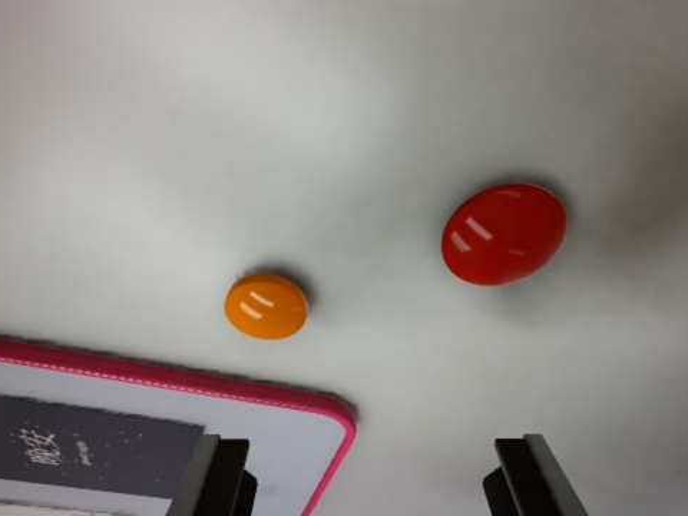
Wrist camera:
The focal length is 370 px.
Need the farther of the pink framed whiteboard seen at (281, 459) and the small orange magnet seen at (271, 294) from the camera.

The pink framed whiteboard.

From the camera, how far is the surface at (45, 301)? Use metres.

0.144 metres.

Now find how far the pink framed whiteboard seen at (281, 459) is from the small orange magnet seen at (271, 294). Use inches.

4.9 inches.

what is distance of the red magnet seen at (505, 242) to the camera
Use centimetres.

11.2 centimetres.

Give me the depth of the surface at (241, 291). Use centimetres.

12.8 centimetres.

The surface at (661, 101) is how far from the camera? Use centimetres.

9.7 centimetres.

